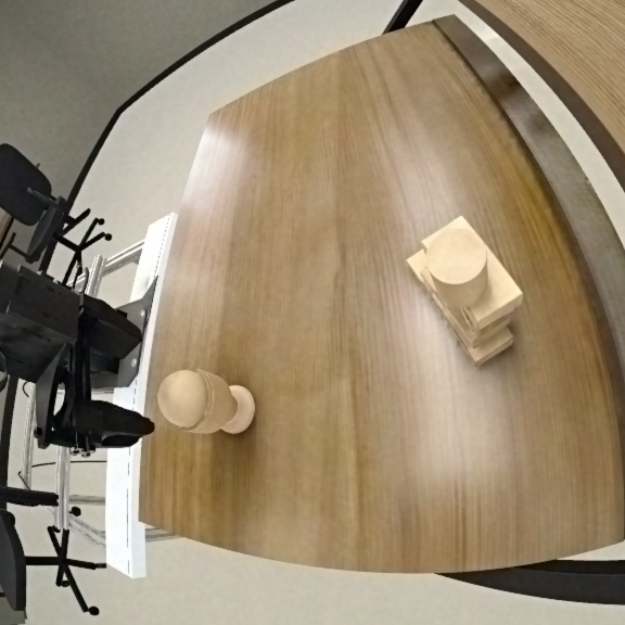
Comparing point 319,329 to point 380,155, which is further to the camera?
point 380,155

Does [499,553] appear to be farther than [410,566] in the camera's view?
No

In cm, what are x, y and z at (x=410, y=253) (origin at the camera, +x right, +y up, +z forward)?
(7.6, 4.5, 25.7)

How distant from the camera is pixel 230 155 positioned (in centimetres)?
43.4

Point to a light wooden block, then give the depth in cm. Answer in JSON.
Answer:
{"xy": [502, 340], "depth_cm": 19.0}

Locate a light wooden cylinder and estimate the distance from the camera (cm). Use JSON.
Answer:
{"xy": [449, 264], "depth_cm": 14.8}

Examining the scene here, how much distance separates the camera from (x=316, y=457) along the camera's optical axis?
23.3cm

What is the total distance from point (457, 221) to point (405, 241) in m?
0.079

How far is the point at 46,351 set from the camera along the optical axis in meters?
0.121

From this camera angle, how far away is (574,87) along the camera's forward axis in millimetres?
95

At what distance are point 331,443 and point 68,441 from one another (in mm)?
169

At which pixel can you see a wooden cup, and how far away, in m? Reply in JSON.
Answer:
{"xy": [219, 408], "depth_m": 0.230}

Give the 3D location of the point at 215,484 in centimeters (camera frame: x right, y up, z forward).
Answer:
(-8.2, -14.7, 26.2)

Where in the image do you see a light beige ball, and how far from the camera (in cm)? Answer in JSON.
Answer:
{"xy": [191, 404], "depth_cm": 21.4}

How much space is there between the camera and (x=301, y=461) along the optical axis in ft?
0.778

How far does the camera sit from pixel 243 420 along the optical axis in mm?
264

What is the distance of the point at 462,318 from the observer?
193 millimetres

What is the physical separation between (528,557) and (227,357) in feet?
0.933

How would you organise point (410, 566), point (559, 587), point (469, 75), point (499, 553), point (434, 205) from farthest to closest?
point (469, 75) > point (434, 205) > point (410, 566) > point (499, 553) > point (559, 587)

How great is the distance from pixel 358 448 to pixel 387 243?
158 mm

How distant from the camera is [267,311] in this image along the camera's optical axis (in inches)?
11.86
